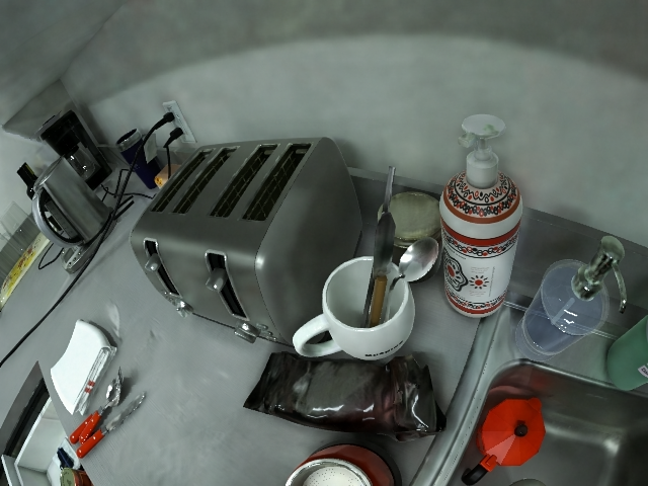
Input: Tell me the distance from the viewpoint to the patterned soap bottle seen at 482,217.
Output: about 0.234m
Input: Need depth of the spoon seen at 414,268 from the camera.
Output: about 0.286m
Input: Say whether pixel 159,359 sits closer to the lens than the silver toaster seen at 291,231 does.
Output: no
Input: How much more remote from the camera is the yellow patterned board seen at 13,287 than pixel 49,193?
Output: about 0.184m
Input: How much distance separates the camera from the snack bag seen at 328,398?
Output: about 0.306m
